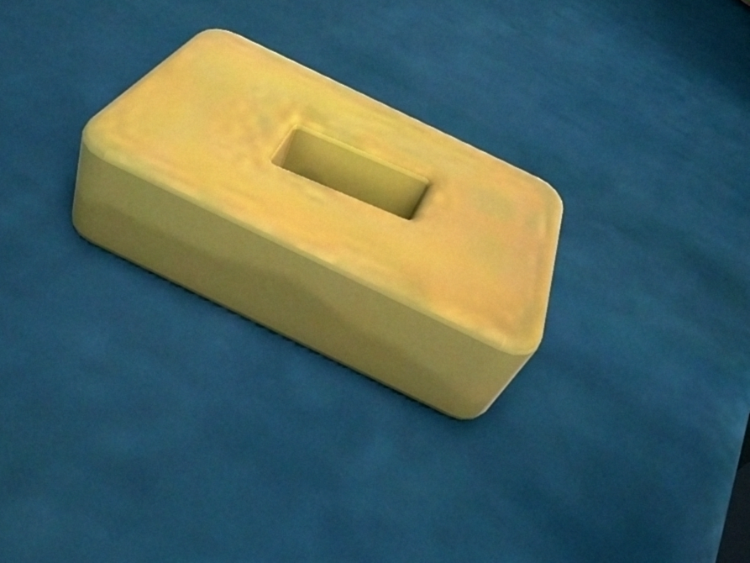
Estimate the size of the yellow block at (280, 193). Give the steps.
Physical span ≈ 11.1 cm
Endpoints: (104, 108), (544, 321)
Apparent span = √((544 - 104)² + (321 - 108)²) = 489 px
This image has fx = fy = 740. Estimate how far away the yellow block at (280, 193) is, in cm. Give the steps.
Distance = focal length × physical span / apparent span = 740 × 11.1 / 489 = 16.8 cm
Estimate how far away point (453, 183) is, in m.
0.194
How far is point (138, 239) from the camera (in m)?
0.173
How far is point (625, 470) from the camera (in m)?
0.183
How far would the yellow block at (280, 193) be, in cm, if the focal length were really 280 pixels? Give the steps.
Distance = focal length × physical span / apparent span = 280 × 11.1 / 489 = 6.4 cm
